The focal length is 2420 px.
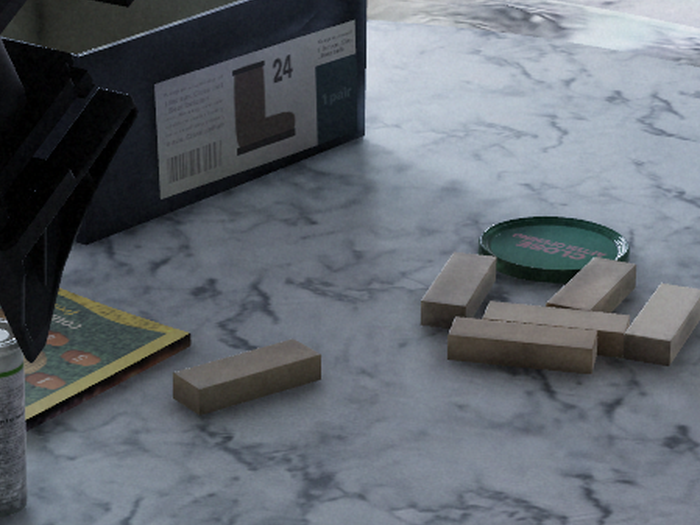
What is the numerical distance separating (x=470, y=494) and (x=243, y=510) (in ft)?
0.348

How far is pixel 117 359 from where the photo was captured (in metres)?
1.246

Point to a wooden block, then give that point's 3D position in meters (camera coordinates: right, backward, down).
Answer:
(222, 374), at (-0.064, -1.214, 0.056)

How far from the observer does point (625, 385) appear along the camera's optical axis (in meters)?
1.248

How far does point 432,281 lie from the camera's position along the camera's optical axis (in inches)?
54.01

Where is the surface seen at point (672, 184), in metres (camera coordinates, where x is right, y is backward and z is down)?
(0.201, -1.525, -0.049)

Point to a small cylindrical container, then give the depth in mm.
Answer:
[3, 388], 1077 mm

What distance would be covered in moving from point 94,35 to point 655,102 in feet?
1.312

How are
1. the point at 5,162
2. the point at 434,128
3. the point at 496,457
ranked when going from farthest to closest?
the point at 434,128 → the point at 496,457 → the point at 5,162

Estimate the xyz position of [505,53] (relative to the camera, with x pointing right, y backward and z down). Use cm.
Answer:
(11.4, -177.8, -15.3)

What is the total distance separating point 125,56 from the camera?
139.3cm

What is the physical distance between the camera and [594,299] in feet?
4.306

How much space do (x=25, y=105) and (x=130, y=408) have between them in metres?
0.230

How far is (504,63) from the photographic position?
1.756 meters

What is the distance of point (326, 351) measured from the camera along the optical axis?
1.280 meters

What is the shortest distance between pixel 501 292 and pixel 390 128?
0.935 ft

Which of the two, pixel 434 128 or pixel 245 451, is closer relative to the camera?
pixel 245 451

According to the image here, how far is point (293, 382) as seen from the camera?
4.048 feet

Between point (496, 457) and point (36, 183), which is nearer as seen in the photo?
point (36, 183)
